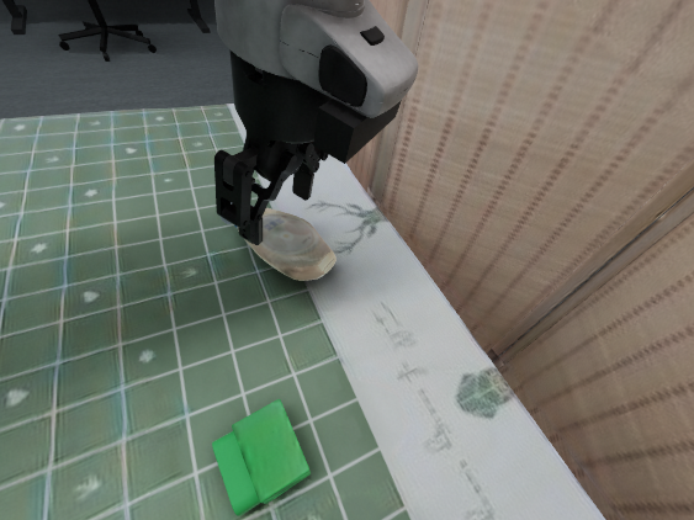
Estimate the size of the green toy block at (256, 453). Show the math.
Physical size: about 6.4 cm
Edge pixels: (240, 420), (277, 497)
Size in the image = sqrt((277 - 240)^2 + (497 - 420)^2) = 85 px
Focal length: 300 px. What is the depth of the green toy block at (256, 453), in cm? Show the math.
Distance from the camera = focal length * physical size / size in the image = 300 * 6.4 / 85 = 22.6 cm
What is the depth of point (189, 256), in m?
0.372
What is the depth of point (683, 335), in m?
0.398
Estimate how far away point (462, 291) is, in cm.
75.2
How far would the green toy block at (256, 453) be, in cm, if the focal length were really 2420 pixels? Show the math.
Distance from the camera = focal length * physical size / size in the image = 2420 * 6.4 / 85 = 182.2 cm
